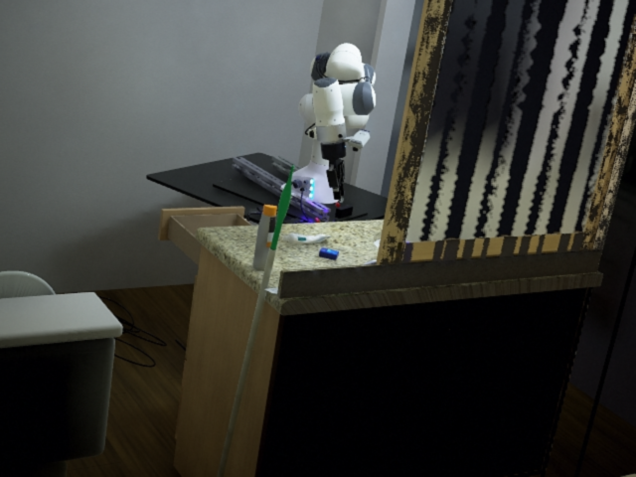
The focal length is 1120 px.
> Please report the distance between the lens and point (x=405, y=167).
3.10 m
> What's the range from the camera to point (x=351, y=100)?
3.33 m
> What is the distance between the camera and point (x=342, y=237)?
3.61 m
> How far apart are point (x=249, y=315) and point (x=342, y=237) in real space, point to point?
0.53 m
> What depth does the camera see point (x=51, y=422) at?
2.84 m
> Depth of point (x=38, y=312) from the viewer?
2.83 m
